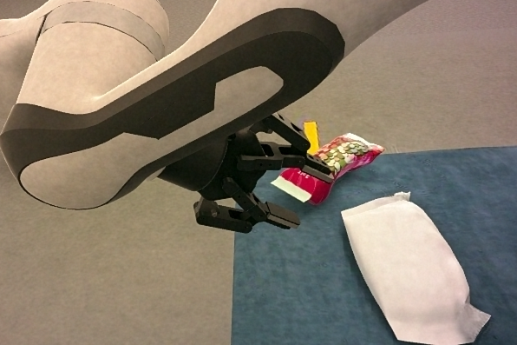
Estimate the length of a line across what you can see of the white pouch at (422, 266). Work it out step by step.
Real size ~ 10.4 cm
Endpoints: (373, 296), (451, 250)
Apparent size = sqrt((451 - 373)**2 + (296 - 250)**2) = 91 px
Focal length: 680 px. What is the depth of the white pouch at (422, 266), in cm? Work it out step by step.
Depth = focal length * real size / apparent size = 680 * 10.4 / 91 = 77.7 cm
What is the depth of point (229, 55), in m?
0.358
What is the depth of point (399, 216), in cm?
81.4
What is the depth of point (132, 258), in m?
2.038
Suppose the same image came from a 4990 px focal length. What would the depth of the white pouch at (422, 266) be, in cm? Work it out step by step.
Depth = focal length * real size / apparent size = 4990 * 10.4 / 91 = 570.3 cm
